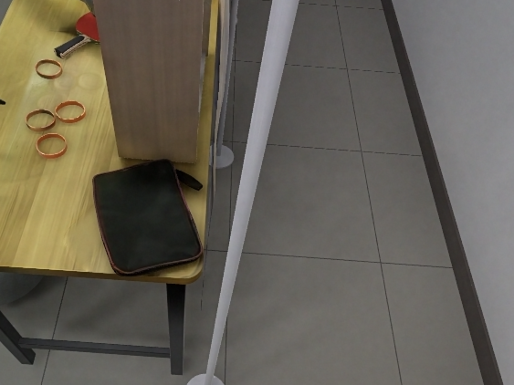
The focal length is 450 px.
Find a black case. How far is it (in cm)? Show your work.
Location: (154, 204)
Edge pixels: (99, 229), (187, 207)
Size in pixels = sqrt((187 - 99)^2 + (229 - 207)^2) = 91 px
Real size ≈ 18.4 cm
Distance = focal length * real size / size in pixels = 450 * 18.4 / 91 = 91.0 cm
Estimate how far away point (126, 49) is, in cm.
77.8
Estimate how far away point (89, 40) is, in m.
1.21
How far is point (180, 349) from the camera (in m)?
1.29
